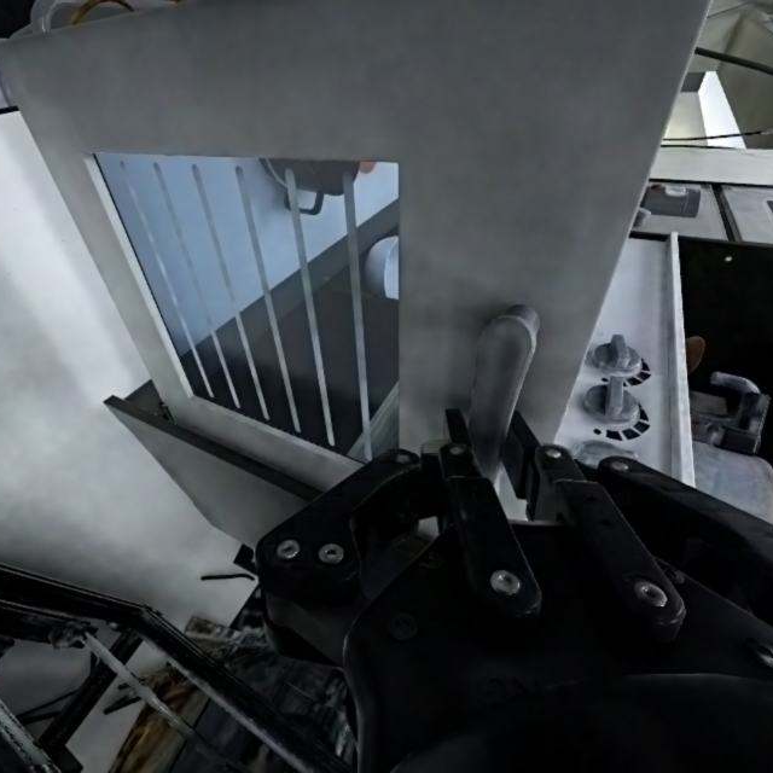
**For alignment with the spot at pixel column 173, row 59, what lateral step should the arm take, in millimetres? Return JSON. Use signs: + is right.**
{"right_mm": -135}

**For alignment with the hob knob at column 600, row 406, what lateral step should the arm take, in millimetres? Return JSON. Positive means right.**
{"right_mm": 135}

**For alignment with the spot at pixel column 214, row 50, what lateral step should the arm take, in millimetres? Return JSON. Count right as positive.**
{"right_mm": -112}

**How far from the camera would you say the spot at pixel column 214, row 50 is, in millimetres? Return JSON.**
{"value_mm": 144}

